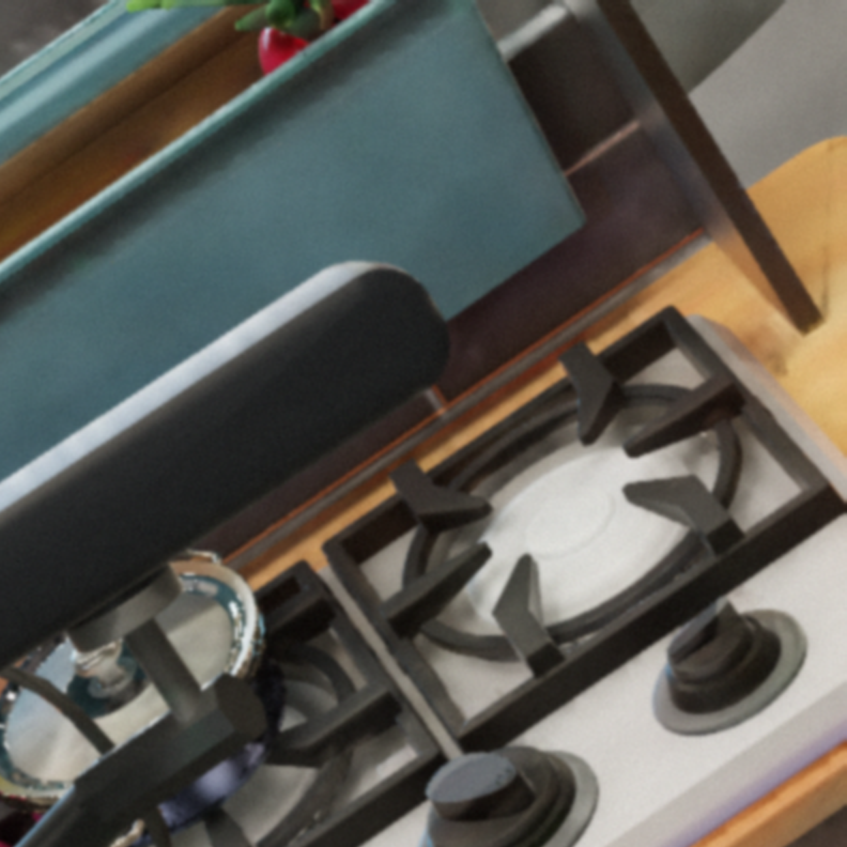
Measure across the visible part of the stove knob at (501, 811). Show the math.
Real size: about 4.6 cm
Edge pixels: (426, 825), (575, 798)
Apparent size = sqrt((575 - 426)^2 + (825 - 798)^2) = 151 px
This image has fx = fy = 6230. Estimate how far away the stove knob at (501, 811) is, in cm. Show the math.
Depth = focal length * real size / apparent size = 6230 * 4.6 / 151 = 189.8 cm
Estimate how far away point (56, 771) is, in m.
1.89
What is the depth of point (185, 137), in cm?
192.1
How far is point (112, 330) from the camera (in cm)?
195.0
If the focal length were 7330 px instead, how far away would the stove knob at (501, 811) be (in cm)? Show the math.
Depth = focal length * real size / apparent size = 7330 * 4.6 / 151 = 223.3 cm
